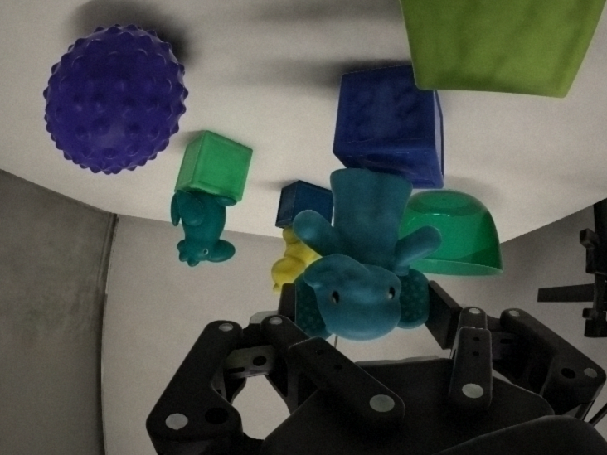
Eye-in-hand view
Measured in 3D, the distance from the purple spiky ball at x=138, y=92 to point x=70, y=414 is 134.3 cm.
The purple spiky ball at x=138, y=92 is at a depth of 11.7 cm.
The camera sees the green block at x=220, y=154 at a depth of 27.7 cm.
